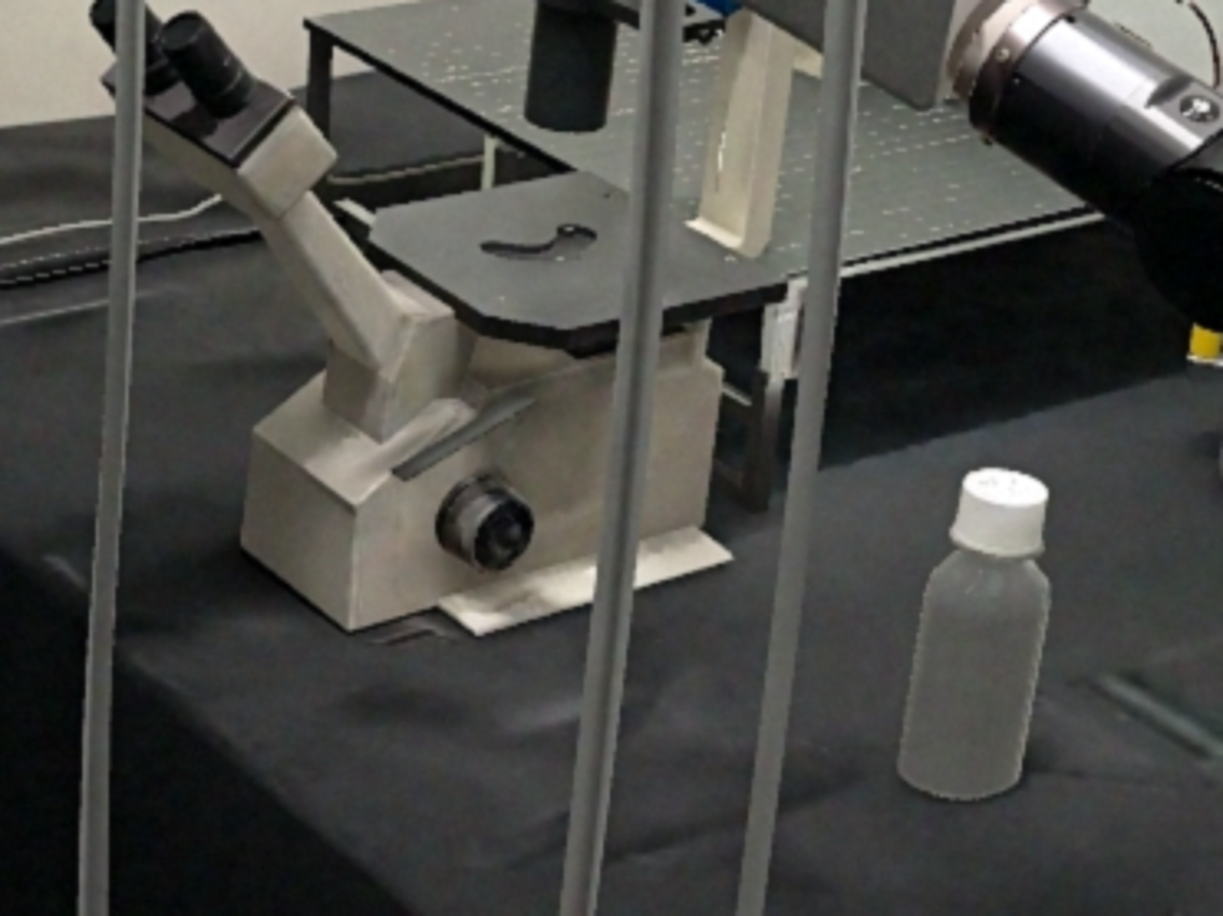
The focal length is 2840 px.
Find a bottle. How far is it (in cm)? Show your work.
Location: (937, 756)
Opposite edges: (916, 655), (1038, 676)
Apparent size = √((1038 − 916)² + (676 − 655)²) = 124 px
True size ≈ 5.9 cm
Depth = focal length × true size ÷ apparent size = 2840 × 5.9 ÷ 124 = 135.1 cm
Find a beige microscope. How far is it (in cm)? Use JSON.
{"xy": [506, 495], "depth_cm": 148.8}
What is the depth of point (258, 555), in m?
1.549
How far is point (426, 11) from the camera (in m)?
2.017
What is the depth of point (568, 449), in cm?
154.2
